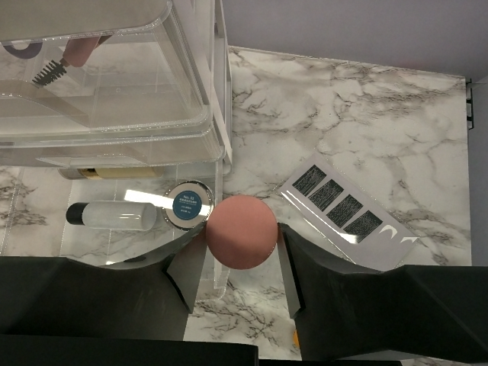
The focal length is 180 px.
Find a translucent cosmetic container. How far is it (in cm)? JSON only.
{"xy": [95, 210], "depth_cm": 20.1}
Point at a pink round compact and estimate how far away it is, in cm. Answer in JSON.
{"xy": [239, 234], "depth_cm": 13.4}
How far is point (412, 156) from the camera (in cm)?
24.4
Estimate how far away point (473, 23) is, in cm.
20.9
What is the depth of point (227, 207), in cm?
14.2
